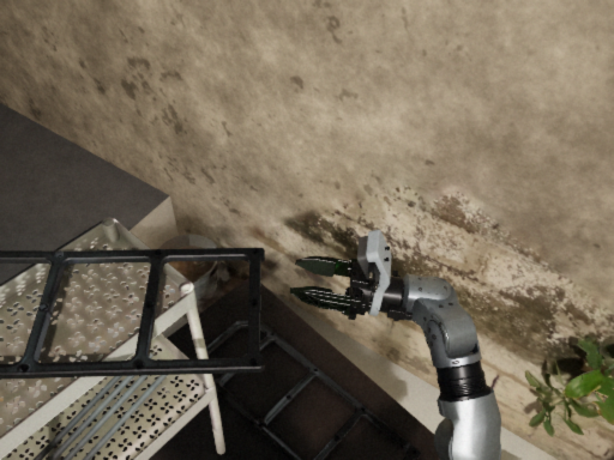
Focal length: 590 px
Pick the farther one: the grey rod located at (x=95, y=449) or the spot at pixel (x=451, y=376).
grey rod located at (x=95, y=449)
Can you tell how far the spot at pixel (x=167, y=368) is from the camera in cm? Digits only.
64.5
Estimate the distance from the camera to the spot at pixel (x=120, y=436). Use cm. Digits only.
89.7
